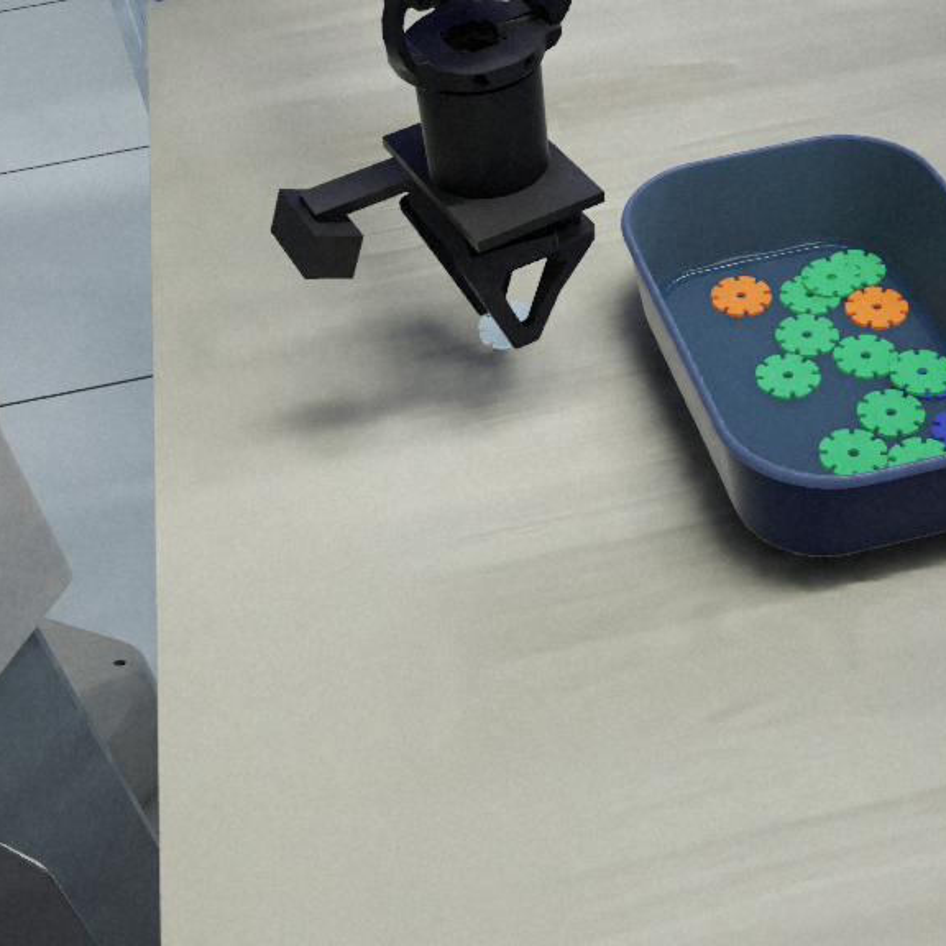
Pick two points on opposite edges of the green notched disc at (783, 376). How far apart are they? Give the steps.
True size ≈ 3.3 cm
Opposite edges: (755, 376), (819, 376)
Size in the image = 819 − 755 = 64 px
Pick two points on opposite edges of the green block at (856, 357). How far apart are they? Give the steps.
True size ≈ 3.2 cm
Opposite edges: (833, 357), (896, 357)
Size in the image = 896 − 833 = 63 px
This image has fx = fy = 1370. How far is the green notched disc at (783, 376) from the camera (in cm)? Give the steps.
Depth = focal length × true size ÷ size in the image = 1370 × 3.3 ÷ 64 = 70.6 cm
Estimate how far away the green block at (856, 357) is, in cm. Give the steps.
Depth = focal length × true size ÷ size in the image = 1370 × 3.2 ÷ 63 = 69.6 cm
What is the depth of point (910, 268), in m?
0.743
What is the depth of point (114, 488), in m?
1.769
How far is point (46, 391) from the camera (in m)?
1.913
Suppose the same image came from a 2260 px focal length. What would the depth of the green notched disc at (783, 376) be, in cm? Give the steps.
Depth = focal length × true size ÷ size in the image = 2260 × 3.3 ÷ 64 = 116.5 cm
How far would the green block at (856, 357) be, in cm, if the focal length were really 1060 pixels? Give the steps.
Depth = focal length × true size ÷ size in the image = 1060 × 3.2 ÷ 63 = 53.8 cm
